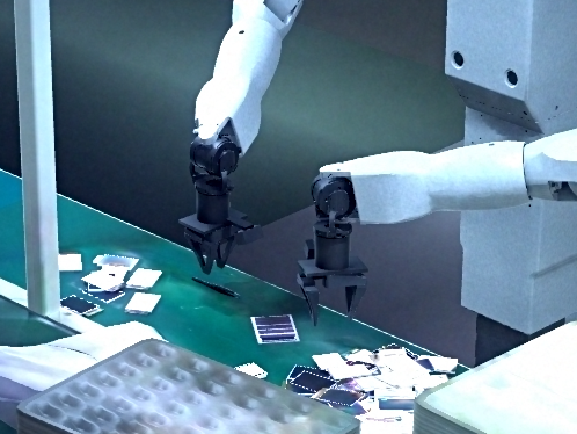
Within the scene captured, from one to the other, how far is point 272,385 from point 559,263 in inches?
35.89

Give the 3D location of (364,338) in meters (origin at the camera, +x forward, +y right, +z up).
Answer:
(4.042, 0.127, -0.203)

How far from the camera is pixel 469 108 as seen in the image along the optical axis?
4219 millimetres

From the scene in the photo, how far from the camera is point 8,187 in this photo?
15.065 feet

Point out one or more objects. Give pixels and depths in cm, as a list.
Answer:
- metal post [36, 255]: 405.9 cm
- dark panel [336, 397]: 382.1 cm

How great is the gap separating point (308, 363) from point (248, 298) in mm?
258

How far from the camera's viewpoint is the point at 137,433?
3.383 meters

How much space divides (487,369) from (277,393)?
326 mm

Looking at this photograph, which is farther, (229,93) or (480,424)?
(229,93)

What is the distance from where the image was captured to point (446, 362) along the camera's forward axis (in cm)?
394.2

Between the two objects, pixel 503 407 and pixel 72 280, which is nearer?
pixel 503 407

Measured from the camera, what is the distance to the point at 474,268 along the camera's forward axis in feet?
14.189

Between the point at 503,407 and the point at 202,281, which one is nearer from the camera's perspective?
the point at 503,407

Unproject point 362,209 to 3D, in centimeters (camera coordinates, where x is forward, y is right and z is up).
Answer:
(383.2, 11.7, 1.2)

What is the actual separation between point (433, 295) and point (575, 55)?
5.999 ft

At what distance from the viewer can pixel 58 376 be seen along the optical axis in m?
3.711

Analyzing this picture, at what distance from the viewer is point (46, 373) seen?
3714 mm

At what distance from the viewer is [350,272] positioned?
12.745 ft
